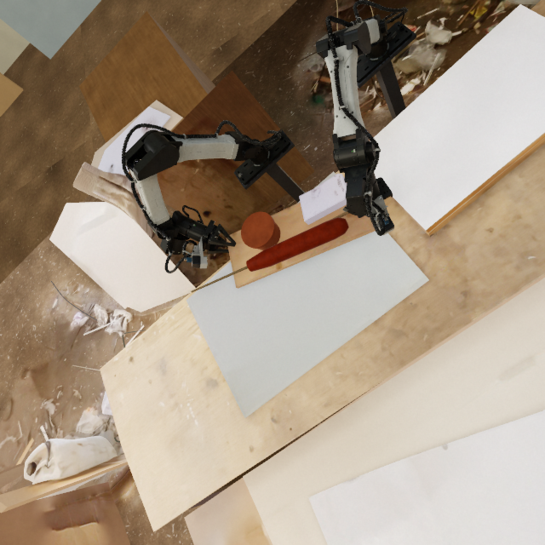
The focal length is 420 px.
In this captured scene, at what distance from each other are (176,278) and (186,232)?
2.496 feet

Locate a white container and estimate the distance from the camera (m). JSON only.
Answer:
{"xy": [69, 457], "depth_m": 2.015}

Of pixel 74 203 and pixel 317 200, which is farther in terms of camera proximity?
pixel 74 203

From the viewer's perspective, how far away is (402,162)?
3.580 ft

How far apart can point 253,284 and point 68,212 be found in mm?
1013

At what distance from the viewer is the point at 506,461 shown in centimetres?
94.0

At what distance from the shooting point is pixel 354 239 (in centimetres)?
113.7

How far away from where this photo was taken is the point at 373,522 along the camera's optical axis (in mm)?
1046

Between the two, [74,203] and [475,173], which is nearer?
[475,173]

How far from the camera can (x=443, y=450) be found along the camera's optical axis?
3.309 feet

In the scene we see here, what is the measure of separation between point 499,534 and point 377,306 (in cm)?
56.1

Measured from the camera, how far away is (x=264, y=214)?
1209 mm

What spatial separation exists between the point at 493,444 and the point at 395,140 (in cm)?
78.7

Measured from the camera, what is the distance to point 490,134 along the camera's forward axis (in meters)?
1.00

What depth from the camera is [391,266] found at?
107.3 centimetres

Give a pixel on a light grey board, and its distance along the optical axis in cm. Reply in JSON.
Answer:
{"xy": [252, 356], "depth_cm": 119.4}

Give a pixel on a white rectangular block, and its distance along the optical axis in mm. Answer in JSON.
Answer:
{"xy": [316, 199], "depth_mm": 1176}

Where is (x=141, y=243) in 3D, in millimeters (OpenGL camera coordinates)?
(-581, 127, -1855)

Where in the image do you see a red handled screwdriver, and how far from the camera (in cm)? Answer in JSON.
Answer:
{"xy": [292, 243], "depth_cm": 115.0}

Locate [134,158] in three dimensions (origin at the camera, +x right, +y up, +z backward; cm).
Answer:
(-36.3, 30.0, -110.1)

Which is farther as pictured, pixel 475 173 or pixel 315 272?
pixel 315 272
